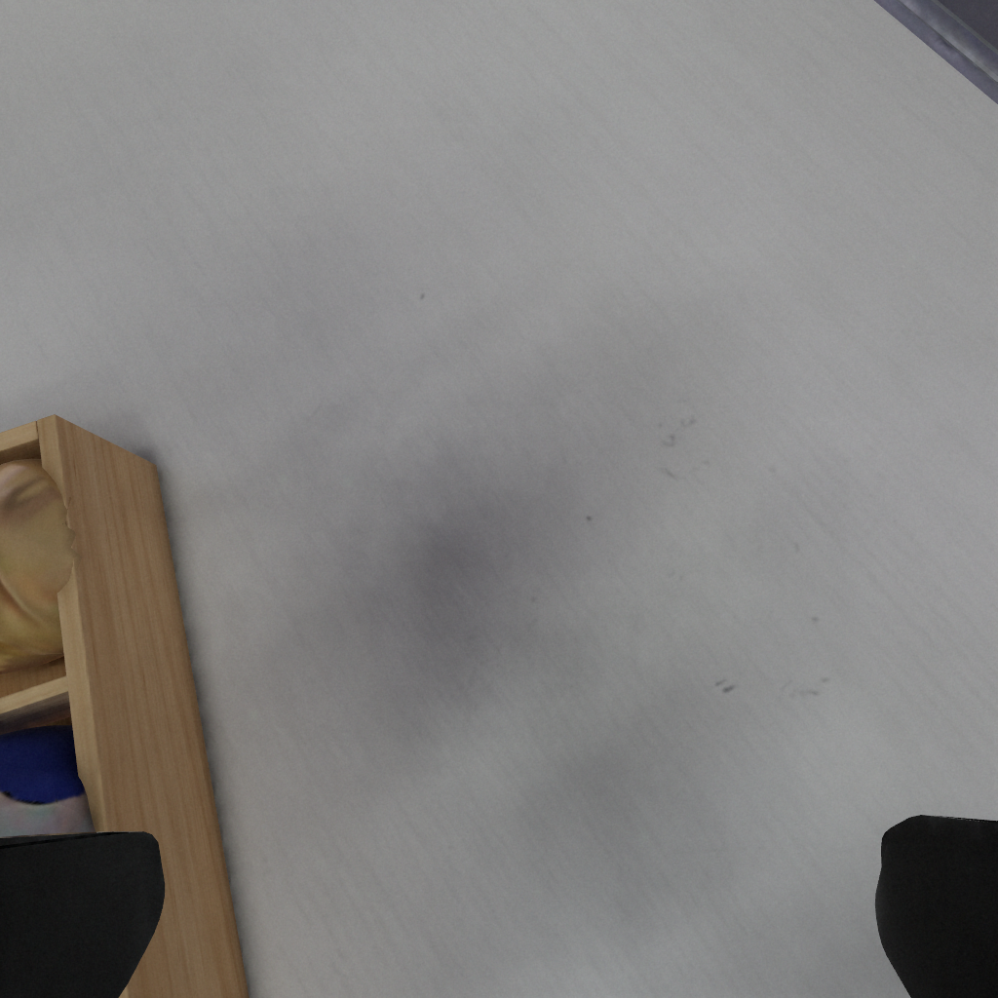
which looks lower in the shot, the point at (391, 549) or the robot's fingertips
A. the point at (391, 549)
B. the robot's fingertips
B
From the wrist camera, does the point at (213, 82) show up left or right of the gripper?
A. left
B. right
A
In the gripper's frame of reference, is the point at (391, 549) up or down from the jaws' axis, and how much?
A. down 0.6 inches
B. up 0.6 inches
A
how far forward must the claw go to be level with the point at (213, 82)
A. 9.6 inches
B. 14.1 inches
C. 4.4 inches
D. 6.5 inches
A
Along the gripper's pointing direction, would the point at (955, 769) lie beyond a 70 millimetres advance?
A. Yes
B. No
A
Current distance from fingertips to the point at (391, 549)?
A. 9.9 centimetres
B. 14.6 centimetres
B
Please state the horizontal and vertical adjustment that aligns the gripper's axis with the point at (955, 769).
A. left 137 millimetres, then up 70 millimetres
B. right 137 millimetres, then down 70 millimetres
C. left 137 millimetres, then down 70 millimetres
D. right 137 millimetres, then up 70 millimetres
B
